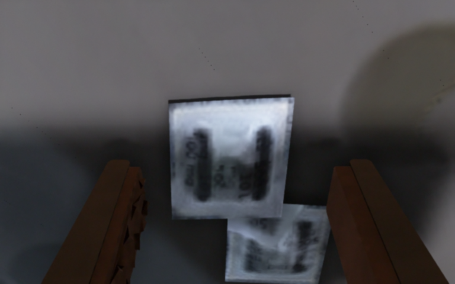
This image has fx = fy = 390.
Sideways distance, fingertips to the small white packet located at (228, 161)?
left by 2 mm
For the next grasp on point (292, 268), shift left or shift right?
a. right
b. left
a. right
How far forward along the gripper's axis does the small white packet located at (228, 161) sit relative to the gripper's fingertips?
6 mm
How far forward along the gripper's axis does point (260, 220) sit relative to the gripper's fingertips?
a. 9 mm
b. 19 mm
a. 9 mm
How far away is point (204, 103) from the hand's fingertips?
19 mm
